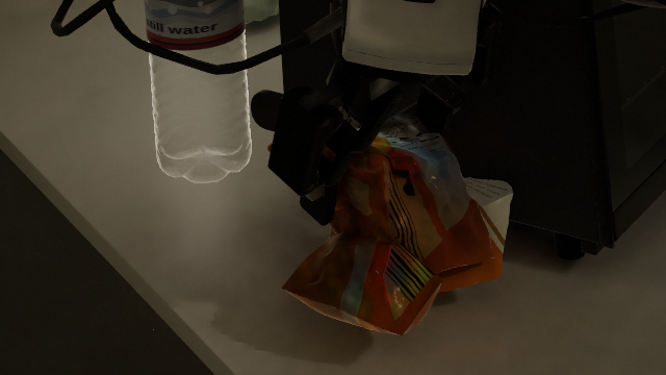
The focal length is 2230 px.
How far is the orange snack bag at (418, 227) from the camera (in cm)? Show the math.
Real span ≈ 10.6 cm
Edges: (354, 324), (459, 167)
Span in pixels = √((459 - 354)² + (324 - 167)²) = 189 px
Distance from the camera = focal length · real span / span in pixels = 2230 · 10.6 / 189 = 125.1 cm
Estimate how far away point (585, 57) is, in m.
1.258
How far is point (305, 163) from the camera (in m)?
1.171
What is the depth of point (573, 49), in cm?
126.0
